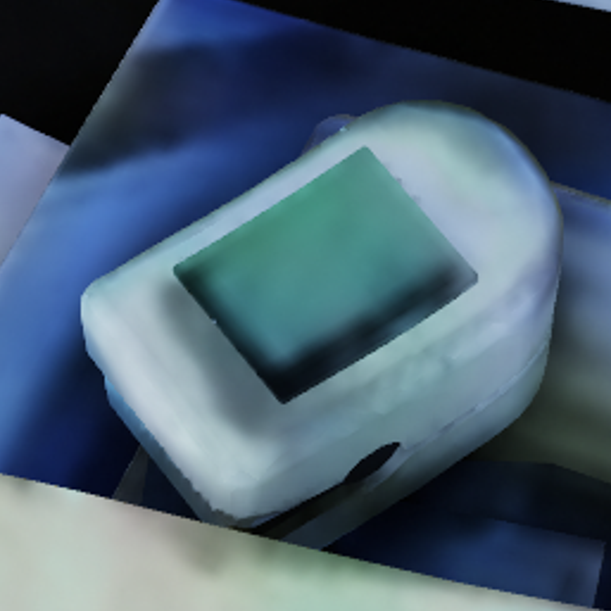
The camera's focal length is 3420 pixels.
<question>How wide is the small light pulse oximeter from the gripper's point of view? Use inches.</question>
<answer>about 1.7 inches</answer>
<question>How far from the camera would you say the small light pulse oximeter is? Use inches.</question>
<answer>about 16.4 inches</answer>
